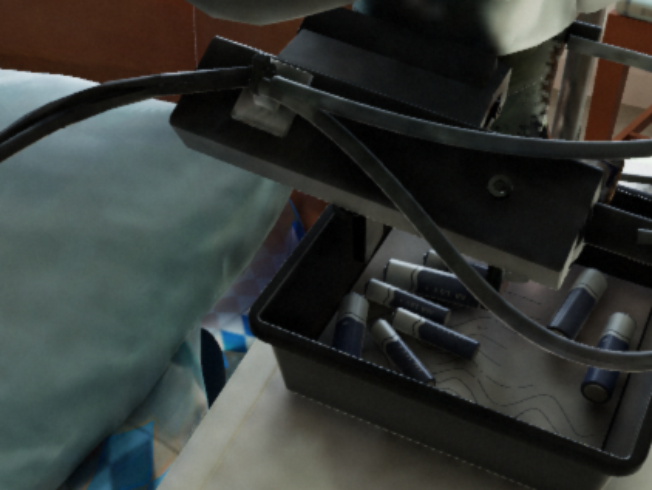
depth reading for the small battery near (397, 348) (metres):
0.46
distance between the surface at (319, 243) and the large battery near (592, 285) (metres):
0.14
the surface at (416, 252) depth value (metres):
0.53
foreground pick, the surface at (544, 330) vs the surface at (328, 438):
surface at (544, 330)
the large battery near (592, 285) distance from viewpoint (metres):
0.49
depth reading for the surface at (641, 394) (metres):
0.42
